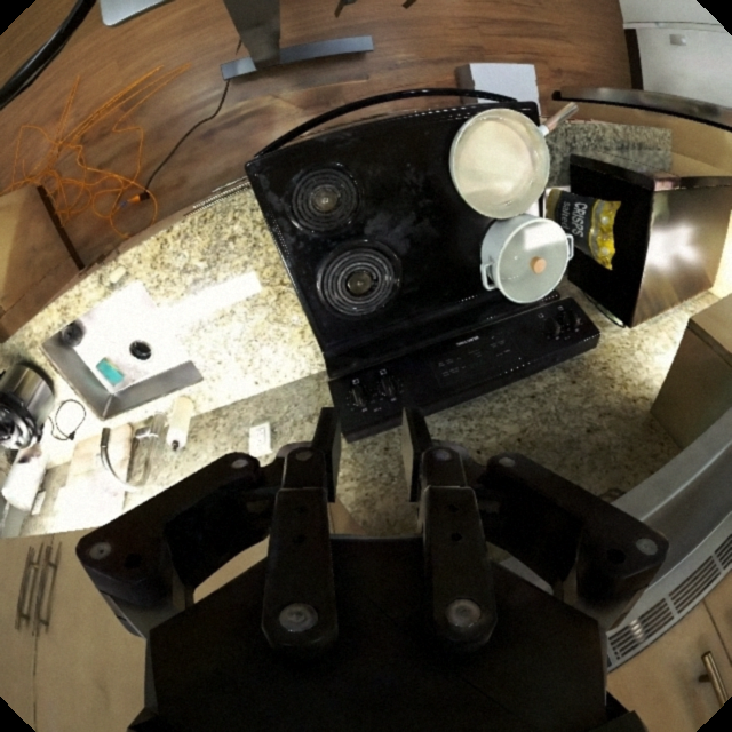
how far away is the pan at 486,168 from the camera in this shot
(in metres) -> 0.713
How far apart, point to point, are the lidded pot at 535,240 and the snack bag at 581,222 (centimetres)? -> 17.8
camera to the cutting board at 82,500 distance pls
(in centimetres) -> 88.5
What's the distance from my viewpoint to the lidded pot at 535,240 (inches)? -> 29.5
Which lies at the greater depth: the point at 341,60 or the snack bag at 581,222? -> point at 341,60
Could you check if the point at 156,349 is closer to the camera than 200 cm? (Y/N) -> Y
